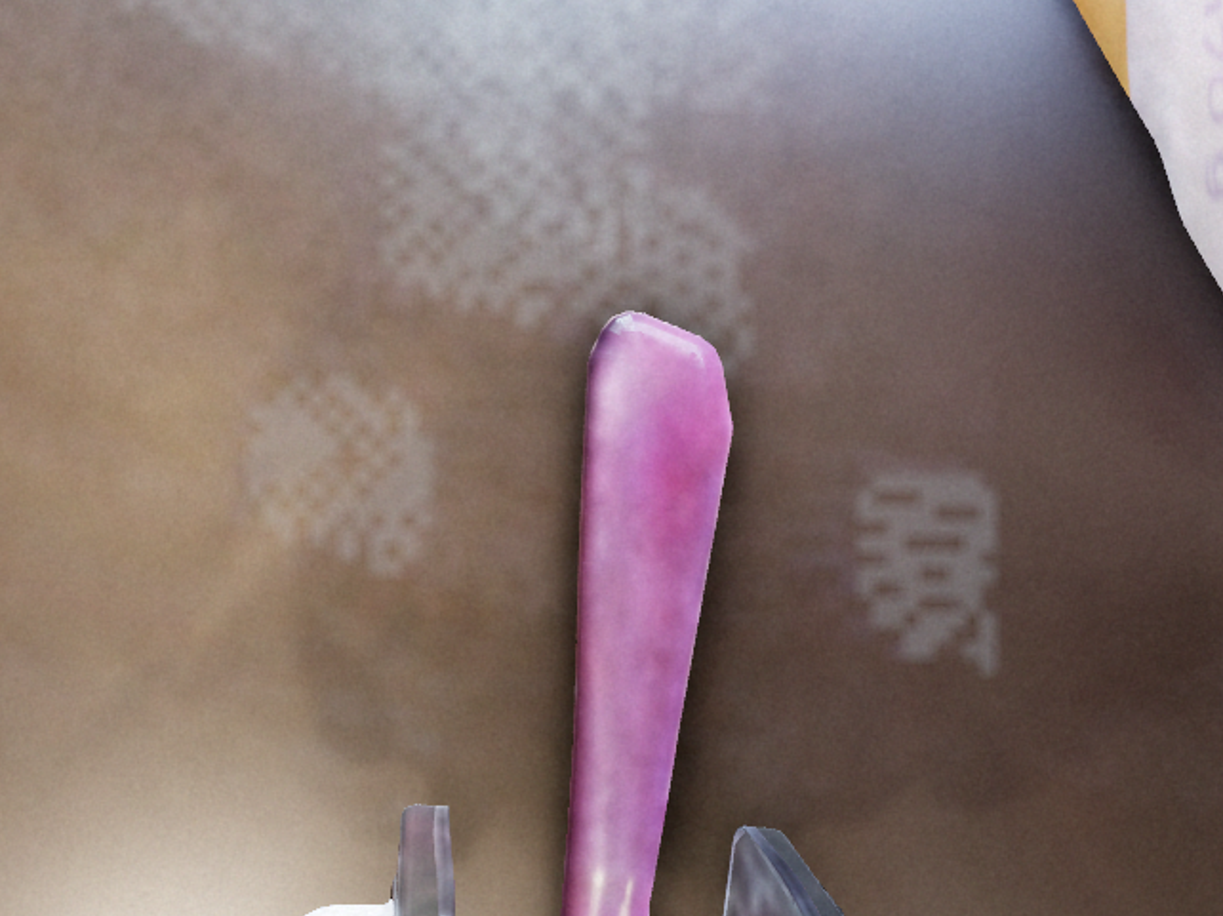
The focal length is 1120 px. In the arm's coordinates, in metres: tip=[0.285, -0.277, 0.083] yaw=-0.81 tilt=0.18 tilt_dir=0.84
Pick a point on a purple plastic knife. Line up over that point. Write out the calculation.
Purple plastic knife: pixel (671, 488)
Where the gripper would land: (581, 858)
Error right in the image: about 0.009 m
Error up in the image: about 0.058 m
Image right, in the arm's axes = (cos(yaw), sin(yaw)) = (cos(-0.81), sin(-0.81)) = (0.689, -0.724)
Image up, in the arm's axes = (-sin(yaw), cos(yaw)) = (0.724, 0.689)
Move = error right * image right + error up * image up = 0.009 * (0.689, -0.724) + 0.058 * (0.724, 0.689) = (0.048, 0.033) m
New position = tip + move = (0.285, -0.277) + (0.048, 0.033) = (0.333, -0.244) m
Distance to move = sqrt(0.048^2 + 0.033^2) = 0.058 m
Lined up already (within 0.02 m)? 0.058 >= 0.02, so no
